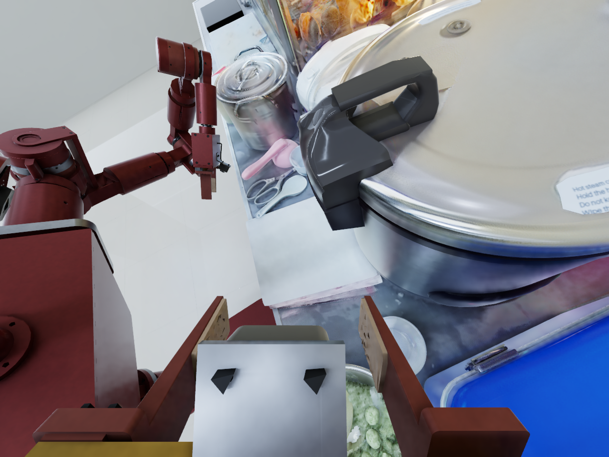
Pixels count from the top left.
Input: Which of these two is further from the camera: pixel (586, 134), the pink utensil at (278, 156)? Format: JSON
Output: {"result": "pink utensil at (278, 156)"}
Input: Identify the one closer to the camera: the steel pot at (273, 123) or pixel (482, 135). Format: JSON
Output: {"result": "pixel (482, 135)"}
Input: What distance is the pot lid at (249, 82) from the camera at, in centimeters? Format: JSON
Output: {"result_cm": 64.0}
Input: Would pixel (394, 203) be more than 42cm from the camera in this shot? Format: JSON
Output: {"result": false}
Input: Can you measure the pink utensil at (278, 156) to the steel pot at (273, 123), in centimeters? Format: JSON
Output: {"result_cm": 9.7}
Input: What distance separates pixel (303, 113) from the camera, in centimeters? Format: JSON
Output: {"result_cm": 82.5}
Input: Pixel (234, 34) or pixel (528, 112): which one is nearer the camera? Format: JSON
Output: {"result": "pixel (528, 112)"}
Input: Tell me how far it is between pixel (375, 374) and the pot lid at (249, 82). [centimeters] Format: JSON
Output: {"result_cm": 72.9}
